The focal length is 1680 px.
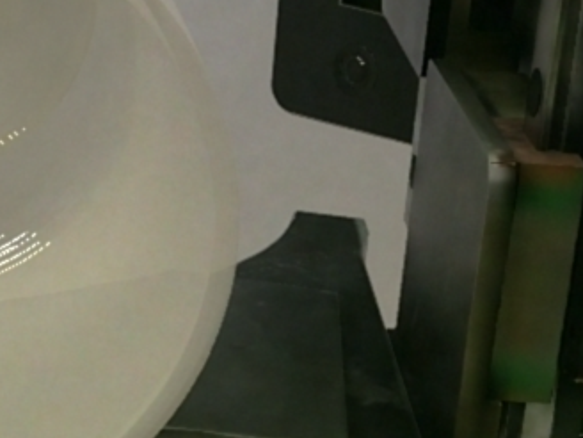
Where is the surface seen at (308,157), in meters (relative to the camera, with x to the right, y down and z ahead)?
(0.007, -0.027, 0.734)

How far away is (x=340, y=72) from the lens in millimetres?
323

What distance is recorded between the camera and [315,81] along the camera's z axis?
12.88 inches

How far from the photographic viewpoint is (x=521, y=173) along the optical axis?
0.635 ft

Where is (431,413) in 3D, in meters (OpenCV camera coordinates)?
(0.017, 0.025, 0.218)

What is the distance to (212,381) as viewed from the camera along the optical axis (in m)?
0.21

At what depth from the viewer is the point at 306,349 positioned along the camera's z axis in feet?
0.75

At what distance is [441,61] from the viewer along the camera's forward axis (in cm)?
23.6

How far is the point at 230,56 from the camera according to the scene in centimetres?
69.5

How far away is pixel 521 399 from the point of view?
0.664 feet

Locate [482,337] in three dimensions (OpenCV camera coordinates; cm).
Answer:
(2.2, 1.4, 19.8)

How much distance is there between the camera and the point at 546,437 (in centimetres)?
21.0
